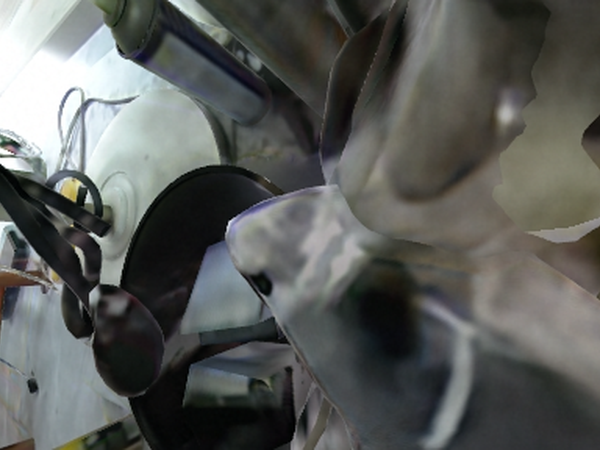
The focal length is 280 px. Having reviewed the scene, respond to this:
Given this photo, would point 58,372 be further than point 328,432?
Yes

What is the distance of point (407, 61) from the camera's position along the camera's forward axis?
0.317ft

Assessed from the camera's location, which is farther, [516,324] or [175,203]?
[175,203]

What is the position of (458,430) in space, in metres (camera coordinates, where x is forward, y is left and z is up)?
(0.103, -0.056, -0.073)

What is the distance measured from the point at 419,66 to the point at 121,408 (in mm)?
614

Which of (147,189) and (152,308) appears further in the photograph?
(147,189)

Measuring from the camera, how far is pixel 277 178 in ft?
1.117

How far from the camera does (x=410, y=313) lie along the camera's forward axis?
0.112 metres

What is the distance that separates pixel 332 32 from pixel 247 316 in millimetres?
193

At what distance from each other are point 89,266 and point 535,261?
29.6 centimetres

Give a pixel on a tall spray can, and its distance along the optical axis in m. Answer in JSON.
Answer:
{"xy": [216, 77], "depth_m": 0.287}

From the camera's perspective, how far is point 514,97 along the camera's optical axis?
3.96 inches

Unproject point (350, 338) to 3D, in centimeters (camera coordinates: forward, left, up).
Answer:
(12.0, -2.1, -4.8)

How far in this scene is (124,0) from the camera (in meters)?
0.217

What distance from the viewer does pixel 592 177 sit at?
0.334ft

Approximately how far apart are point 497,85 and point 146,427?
31.2cm

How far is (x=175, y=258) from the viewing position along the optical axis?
296 millimetres

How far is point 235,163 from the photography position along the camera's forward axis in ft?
1.250
